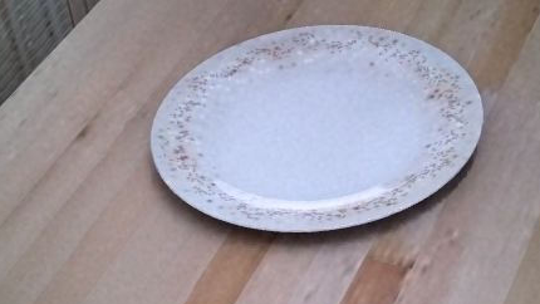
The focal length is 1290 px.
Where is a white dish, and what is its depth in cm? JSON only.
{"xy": [368, 147], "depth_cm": 97.8}
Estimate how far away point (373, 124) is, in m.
0.998
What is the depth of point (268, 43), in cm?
107.7
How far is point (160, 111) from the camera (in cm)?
101.9
